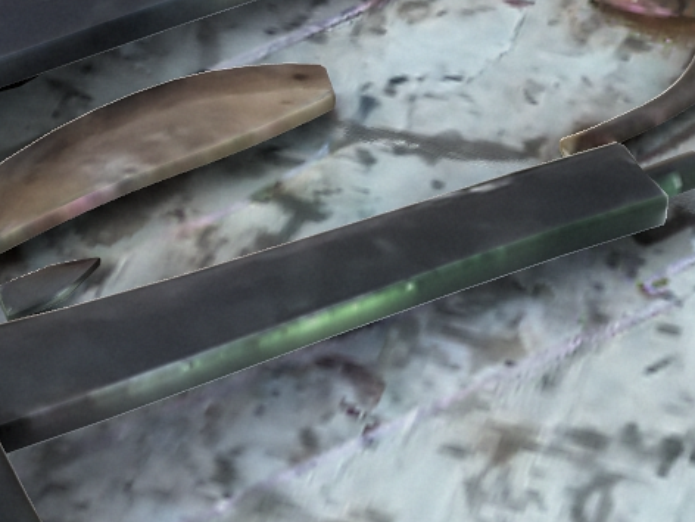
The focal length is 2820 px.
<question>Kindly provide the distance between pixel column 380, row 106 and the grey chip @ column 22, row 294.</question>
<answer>162 millimeters.</answer>
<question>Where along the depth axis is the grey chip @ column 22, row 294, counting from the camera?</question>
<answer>1004 millimeters.</answer>
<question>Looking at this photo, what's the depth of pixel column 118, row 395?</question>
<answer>925 millimeters.</answer>
